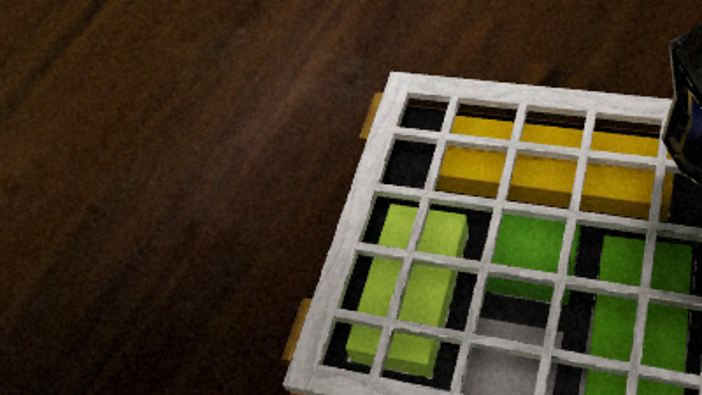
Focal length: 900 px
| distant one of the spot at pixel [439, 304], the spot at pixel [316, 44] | The spot at pixel [316, 44]. |
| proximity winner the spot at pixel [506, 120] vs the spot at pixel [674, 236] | The spot at pixel [674, 236]. |
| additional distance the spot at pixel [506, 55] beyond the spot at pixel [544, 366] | 10cm. |
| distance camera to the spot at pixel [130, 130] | 38cm. |
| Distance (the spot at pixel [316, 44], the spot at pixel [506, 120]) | 10cm. |
